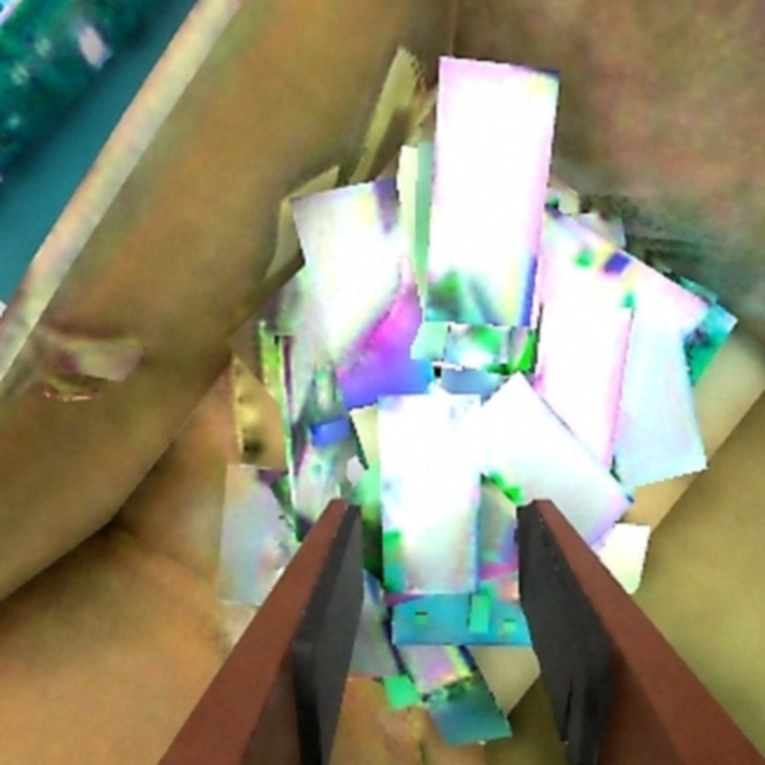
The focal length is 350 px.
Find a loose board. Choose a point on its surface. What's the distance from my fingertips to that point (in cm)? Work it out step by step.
Where the fingertips would meet: pixel (440, 552), depth: about 8.4 cm
Loose board: pixel (423, 538), depth: about 9.8 cm
Forward = object depth - fingertip depth = 9.8 - 8.4 = 1.4 cm
Right of the fingertips: about -0.4 cm
Down from the fingertips: about 0.3 cm
Distance = sqrt(forward^2 + right^2 + down^2) = sqrt(1.4^2 + (-0.4)^2 + 0.3^2) = 1.5 cm
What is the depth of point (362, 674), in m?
0.135
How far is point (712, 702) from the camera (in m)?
0.039
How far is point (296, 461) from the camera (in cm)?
9.5
